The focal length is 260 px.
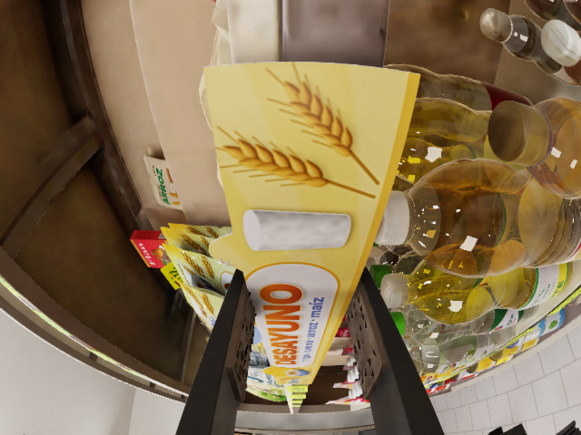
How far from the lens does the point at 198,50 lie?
0.515 ft

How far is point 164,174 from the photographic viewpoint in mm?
382

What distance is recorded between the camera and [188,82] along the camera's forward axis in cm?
17.5

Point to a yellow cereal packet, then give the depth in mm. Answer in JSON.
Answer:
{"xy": [201, 303], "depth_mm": 220}

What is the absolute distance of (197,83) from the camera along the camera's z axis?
0.176 metres

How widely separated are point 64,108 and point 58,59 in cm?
7.7

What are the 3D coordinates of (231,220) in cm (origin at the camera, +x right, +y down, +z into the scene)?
(-1.5, 0.1, 6.6)

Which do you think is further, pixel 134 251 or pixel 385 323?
pixel 134 251

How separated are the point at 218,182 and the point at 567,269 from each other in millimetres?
389

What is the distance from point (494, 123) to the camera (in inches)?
3.71

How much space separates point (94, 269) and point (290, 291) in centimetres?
42.0

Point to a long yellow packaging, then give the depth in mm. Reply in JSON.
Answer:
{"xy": [317, 168], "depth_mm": 55}

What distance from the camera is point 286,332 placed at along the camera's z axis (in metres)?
0.122

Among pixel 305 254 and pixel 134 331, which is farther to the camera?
pixel 134 331

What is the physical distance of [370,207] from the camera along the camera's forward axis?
0.063 meters

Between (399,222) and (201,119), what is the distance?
0.561 feet

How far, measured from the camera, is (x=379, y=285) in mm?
282

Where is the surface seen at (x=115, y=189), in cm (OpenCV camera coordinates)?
(-32.8, -5.2, 41.2)
